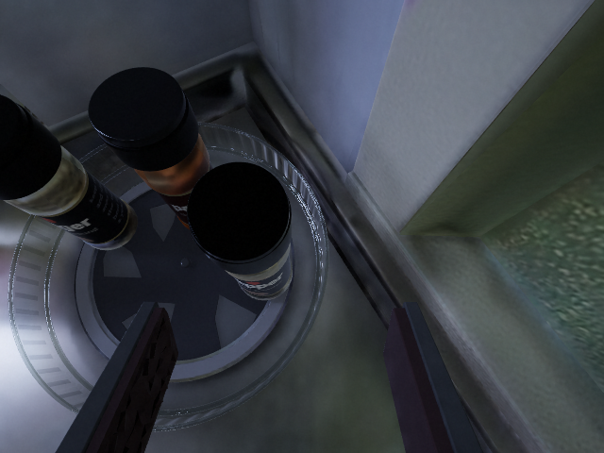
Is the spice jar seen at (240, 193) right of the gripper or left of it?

left

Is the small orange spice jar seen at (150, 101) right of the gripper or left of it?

left

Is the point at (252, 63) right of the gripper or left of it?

left

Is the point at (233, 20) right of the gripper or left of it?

left

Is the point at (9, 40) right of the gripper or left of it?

left

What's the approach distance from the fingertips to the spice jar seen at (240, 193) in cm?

approx. 5.6 cm

